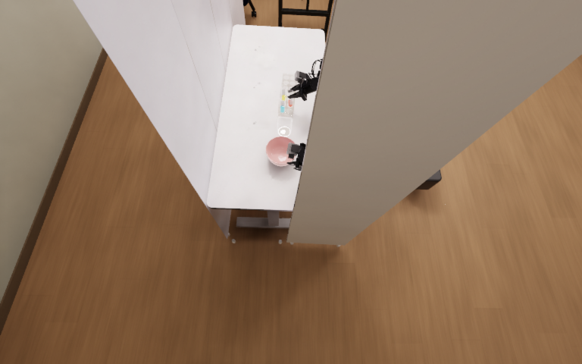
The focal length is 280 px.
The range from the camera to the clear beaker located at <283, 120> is 139.4 cm.
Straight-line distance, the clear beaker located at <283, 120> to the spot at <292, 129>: 6.8 cm.
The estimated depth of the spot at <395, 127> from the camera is 62.6 cm.
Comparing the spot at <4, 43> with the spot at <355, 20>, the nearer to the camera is the spot at <355, 20>.
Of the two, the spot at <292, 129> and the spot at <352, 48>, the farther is the spot at <292, 129>.
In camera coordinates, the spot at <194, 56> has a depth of 101.9 cm.
